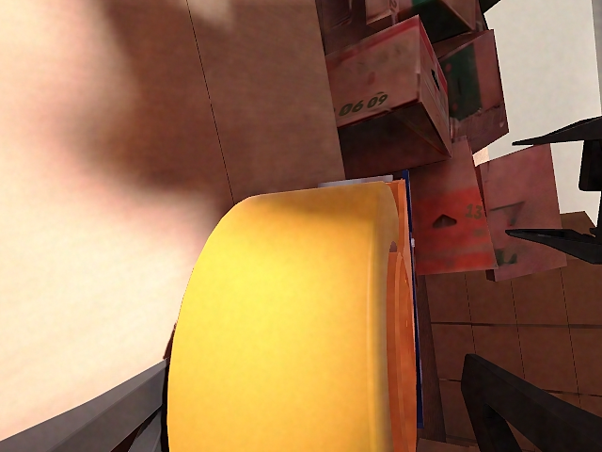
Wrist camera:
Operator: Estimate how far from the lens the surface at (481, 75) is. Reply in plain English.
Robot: I'd say 122.1 cm.
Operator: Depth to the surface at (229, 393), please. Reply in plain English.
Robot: Looks like 8.3 cm.
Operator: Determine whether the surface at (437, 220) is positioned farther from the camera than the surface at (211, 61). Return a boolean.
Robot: true
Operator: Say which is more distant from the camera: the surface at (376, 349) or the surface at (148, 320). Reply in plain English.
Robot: The surface at (148, 320) is farther.
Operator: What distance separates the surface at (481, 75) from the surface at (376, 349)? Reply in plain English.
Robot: I get 144.0 cm.
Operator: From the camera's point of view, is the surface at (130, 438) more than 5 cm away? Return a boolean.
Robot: true
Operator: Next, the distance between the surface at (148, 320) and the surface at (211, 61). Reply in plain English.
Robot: 11.4 cm or so.
